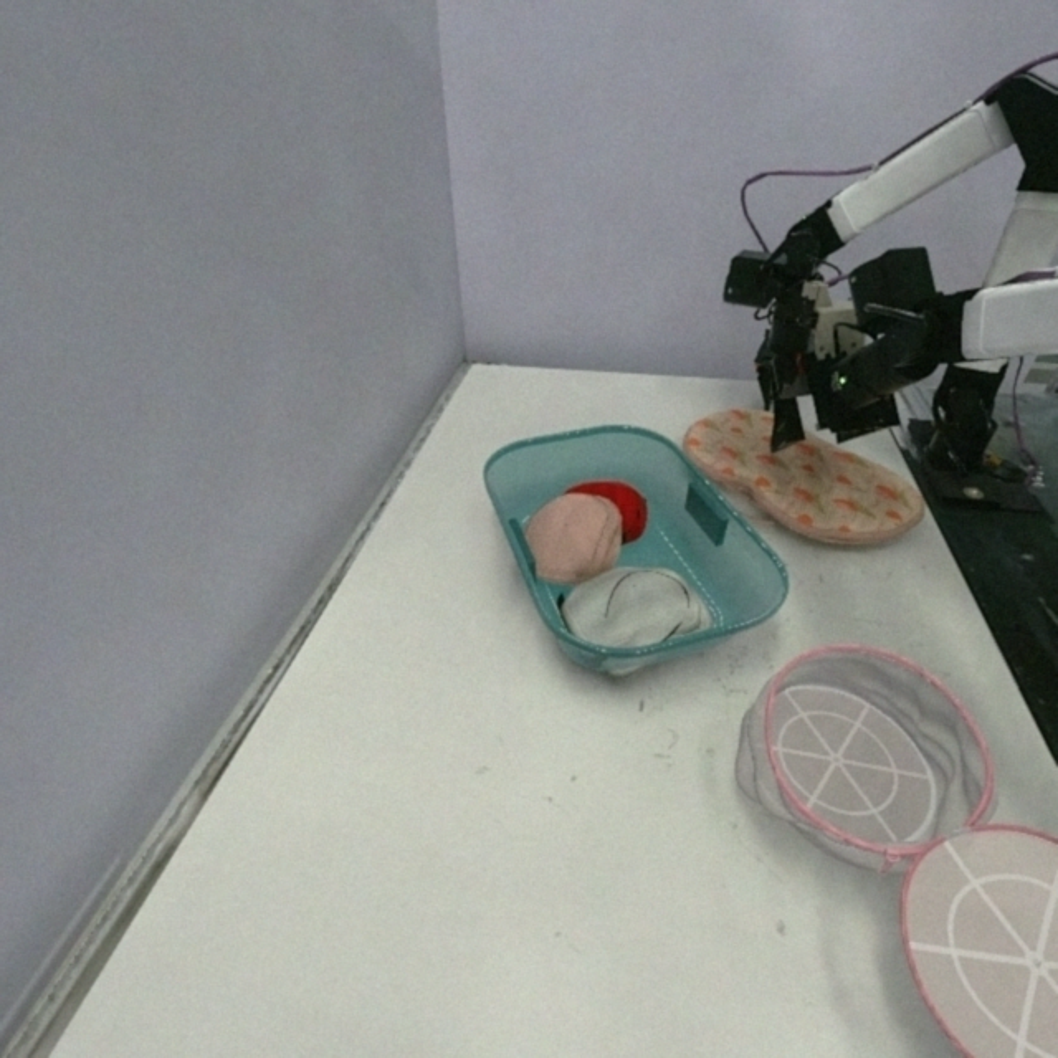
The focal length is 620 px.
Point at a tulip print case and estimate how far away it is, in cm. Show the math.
Pixel: (729, 450)
Endpoints: (689, 427), (907, 531)
Span in the image = √((907 − 689)² + (531 − 427)²) = 242 px
Physical span ≈ 31.4 cm
Depth = focal length × physical span / span in the image = 620 × 31.4 / 242 = 80.4 cm
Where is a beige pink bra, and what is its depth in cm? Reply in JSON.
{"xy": [572, 546], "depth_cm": 67.5}
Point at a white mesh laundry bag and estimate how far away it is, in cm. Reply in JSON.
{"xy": [976, 924], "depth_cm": 36.9}
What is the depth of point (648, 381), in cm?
110.1
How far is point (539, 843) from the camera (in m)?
0.48
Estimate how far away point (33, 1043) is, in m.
0.41
